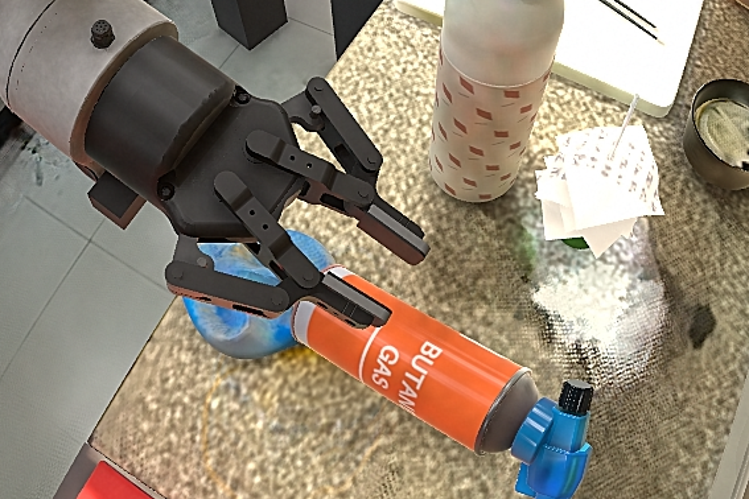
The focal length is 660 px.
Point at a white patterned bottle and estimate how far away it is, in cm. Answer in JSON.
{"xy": [496, 112], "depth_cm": 43.9}
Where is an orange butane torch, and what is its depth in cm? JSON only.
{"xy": [468, 401], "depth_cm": 39.0}
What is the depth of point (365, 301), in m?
0.31
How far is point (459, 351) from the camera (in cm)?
41.1
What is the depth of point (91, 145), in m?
0.29
